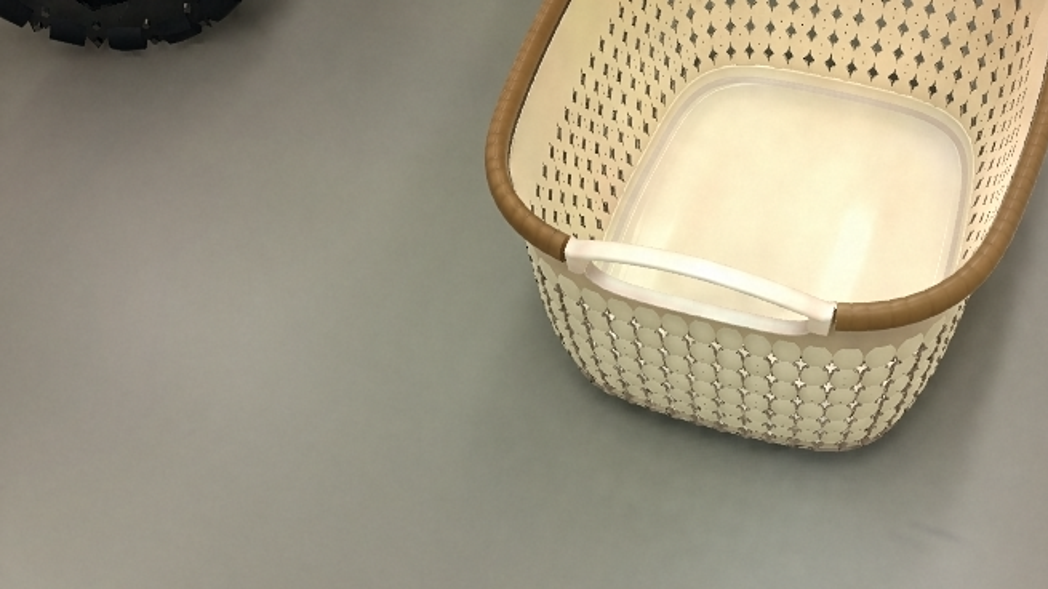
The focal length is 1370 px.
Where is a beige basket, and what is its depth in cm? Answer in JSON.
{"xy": [754, 280], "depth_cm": 53.5}
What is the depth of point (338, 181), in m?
0.80
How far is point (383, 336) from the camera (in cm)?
74.2
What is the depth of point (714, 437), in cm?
69.6
